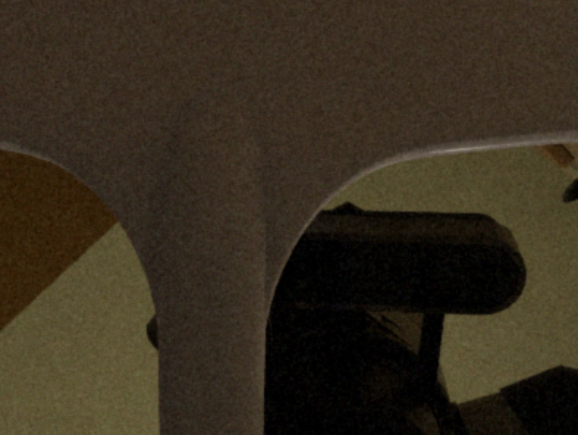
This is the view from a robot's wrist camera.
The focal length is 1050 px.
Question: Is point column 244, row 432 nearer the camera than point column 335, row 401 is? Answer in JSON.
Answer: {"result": true}

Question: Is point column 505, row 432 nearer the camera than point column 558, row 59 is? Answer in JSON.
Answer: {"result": false}

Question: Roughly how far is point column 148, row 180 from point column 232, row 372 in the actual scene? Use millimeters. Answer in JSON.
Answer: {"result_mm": 27}

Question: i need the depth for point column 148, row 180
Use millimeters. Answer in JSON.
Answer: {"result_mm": 135}

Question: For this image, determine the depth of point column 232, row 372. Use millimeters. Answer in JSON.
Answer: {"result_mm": 131}

